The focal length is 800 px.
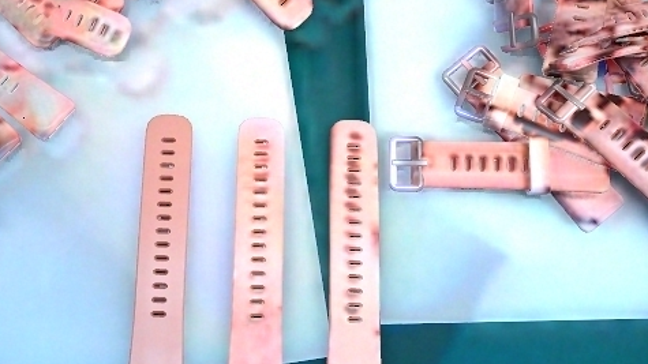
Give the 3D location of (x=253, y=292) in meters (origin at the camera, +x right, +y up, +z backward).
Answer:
(-0.026, -0.040, -0.292)

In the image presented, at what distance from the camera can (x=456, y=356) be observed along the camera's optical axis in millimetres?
302

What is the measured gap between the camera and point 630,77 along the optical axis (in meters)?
0.326

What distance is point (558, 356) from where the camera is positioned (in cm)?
30.6

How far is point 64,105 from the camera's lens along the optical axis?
1.000 ft

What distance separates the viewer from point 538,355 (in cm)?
30.5

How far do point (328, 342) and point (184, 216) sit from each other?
71mm

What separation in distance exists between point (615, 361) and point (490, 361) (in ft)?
0.153

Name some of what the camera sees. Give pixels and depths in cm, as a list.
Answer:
- long watch strap [360, 348]: 29.4 cm
- long pink strap [148, 340]: 28.8 cm

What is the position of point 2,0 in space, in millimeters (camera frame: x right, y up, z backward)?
(-129, 73, -310)

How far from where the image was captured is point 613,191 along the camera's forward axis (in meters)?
0.318

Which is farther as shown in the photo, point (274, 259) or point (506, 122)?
point (506, 122)

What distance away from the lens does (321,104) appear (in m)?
0.320

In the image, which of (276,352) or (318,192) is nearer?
(276,352)

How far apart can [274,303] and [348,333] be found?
0.095 feet

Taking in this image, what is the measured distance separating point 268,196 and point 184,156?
1.43 inches

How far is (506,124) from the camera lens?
317mm
